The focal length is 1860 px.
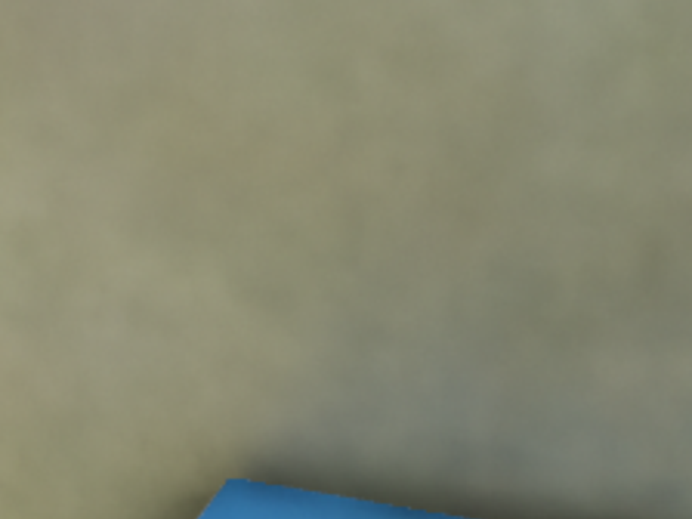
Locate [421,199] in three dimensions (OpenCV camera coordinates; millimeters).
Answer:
(8, -7, 212)

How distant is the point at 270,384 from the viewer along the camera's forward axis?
0.226m

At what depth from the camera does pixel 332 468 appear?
0.747 feet

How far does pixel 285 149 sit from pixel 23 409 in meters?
0.052

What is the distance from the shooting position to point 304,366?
22.4 cm

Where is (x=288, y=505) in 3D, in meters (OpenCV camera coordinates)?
(-0.007, 0.030, 0.225)

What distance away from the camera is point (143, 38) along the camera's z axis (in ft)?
0.706

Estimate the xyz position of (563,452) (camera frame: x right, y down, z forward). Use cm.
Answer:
(2.5, 2.2, 21.8)

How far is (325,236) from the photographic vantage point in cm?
21.7

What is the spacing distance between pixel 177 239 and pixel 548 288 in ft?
0.146

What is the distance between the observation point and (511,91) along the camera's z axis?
20.5 cm

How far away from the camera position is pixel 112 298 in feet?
0.748

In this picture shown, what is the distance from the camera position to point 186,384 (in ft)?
0.752

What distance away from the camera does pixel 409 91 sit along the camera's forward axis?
208 mm
